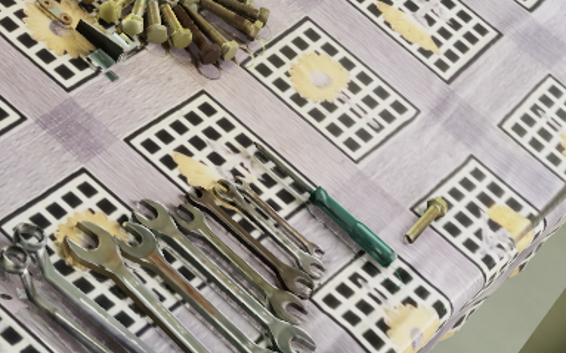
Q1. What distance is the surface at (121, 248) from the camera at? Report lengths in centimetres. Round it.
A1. 176

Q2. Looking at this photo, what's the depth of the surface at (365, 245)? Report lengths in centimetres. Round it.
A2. 190

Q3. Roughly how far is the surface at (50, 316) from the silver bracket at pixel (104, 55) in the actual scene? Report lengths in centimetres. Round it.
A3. 31

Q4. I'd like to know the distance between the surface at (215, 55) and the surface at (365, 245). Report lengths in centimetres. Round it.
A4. 21

